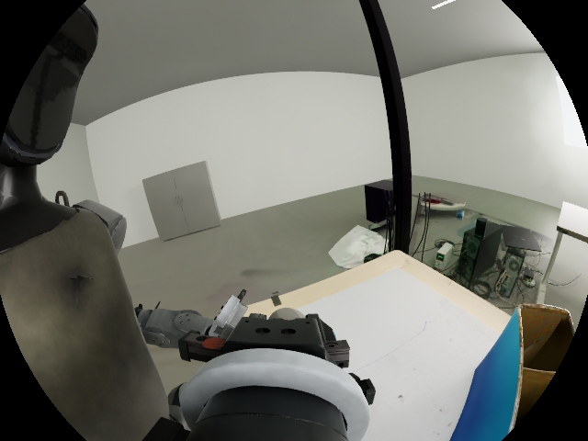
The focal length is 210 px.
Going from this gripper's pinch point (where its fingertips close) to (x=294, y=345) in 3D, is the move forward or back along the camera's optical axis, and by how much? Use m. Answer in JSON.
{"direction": "back", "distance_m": 0.100}

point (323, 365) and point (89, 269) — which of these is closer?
point (323, 365)

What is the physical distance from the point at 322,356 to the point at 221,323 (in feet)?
0.607

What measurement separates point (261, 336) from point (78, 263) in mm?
156

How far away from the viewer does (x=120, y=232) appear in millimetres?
206

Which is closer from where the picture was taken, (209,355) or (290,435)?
(290,435)

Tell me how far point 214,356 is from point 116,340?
124 mm

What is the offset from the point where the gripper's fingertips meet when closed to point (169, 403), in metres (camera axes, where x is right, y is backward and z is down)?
(-0.241, -0.083, 0.281)

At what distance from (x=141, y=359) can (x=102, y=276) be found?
0.107m

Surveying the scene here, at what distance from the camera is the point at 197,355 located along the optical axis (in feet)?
0.246

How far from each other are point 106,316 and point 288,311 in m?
0.155

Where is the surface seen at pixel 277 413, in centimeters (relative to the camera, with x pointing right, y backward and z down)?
(-0.4, -3.5, 4.6)

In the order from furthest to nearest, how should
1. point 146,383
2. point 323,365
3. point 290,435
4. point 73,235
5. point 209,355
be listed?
1. point 146,383
2. point 73,235
3. point 209,355
4. point 323,365
5. point 290,435

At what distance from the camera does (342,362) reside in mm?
74

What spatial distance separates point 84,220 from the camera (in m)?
0.127

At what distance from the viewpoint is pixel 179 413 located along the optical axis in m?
0.205

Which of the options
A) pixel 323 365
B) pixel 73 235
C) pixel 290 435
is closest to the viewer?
pixel 290 435

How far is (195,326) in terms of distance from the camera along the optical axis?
0.253m

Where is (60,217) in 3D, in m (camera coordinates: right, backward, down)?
(-0.195, -0.095, -0.003)

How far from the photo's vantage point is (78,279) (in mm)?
88

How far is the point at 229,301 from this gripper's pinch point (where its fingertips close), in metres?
0.103

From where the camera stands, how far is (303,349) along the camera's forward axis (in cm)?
6.2

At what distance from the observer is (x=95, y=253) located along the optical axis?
123 mm

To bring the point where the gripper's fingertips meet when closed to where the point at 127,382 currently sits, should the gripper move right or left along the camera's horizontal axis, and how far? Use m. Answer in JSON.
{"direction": "left", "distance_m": 0.142}

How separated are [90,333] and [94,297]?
31 millimetres

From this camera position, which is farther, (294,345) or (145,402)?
(145,402)

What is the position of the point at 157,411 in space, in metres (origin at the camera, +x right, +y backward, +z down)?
(-0.161, -0.133, 0.225)
